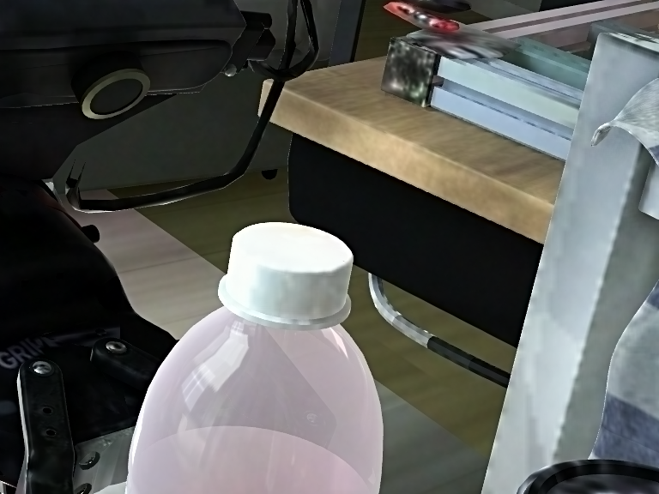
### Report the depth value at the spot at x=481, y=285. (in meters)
Somewhere near 0.836 meters.

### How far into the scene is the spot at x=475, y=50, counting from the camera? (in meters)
About 0.870 meters.

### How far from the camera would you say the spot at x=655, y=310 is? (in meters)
The spot at x=655, y=310 sits about 0.359 meters away.

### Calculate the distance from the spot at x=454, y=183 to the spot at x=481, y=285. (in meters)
About 0.078 meters, straight-line.

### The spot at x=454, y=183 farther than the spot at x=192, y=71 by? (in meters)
Roughly 0.376 meters farther from the camera.

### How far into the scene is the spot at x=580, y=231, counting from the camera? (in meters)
Maybe 0.421 meters.

